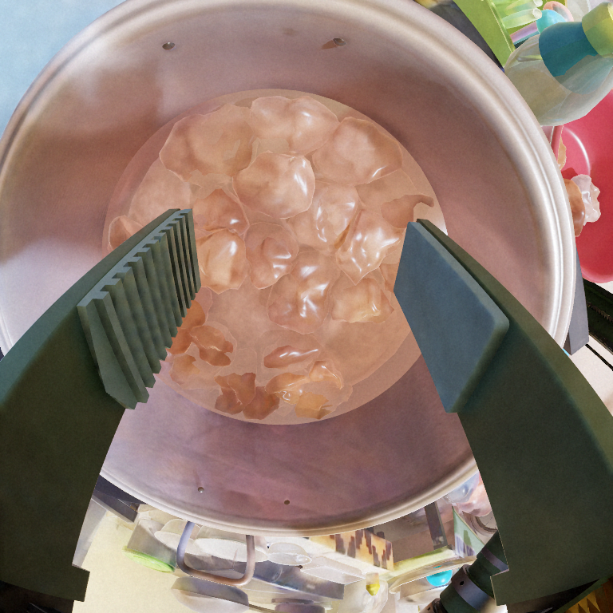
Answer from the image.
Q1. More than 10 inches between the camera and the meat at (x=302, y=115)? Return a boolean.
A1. false

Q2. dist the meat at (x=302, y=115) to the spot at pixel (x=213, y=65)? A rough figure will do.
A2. The vector from the meat at (x=302, y=115) to the spot at pixel (x=213, y=65) has a length of 2 inches.

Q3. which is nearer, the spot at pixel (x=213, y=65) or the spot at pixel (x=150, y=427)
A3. Between the spot at pixel (x=213, y=65) and the spot at pixel (x=150, y=427), the lens is nearest to the spot at pixel (x=213, y=65).

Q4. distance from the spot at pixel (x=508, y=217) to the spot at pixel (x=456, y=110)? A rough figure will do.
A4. Measured point to point, the spot at pixel (x=508, y=217) and the spot at pixel (x=456, y=110) are 2 inches apart.

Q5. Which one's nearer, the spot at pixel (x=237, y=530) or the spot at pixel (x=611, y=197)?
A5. Of the spot at pixel (x=237, y=530) and the spot at pixel (x=611, y=197), the lower depth value goes to the spot at pixel (x=237, y=530).

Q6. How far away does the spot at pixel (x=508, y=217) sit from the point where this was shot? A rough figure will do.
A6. The distance between the lens and the spot at pixel (x=508, y=217) is 4 inches.

